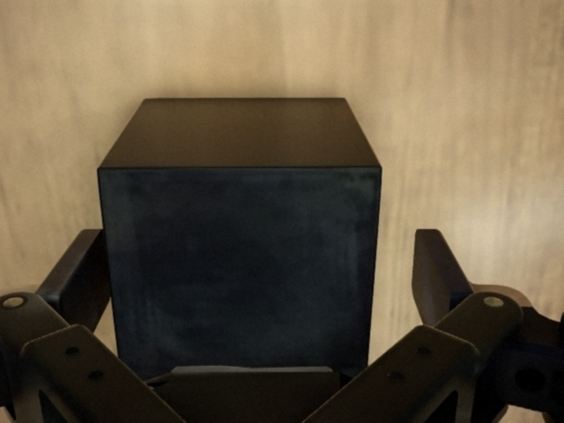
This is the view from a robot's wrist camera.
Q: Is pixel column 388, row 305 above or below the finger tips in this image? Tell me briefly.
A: In the image, pixel column 388, row 305 is below the finger tips.
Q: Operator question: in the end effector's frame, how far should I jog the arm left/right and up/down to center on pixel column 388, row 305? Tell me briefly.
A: Shift 46 millimetres right and 44 millimetres down.
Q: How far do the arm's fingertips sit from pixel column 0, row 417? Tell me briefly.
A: 145 millimetres away.
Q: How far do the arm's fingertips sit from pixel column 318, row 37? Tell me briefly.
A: 67 millimetres away.
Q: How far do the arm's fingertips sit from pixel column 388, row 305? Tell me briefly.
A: 73 millimetres away.
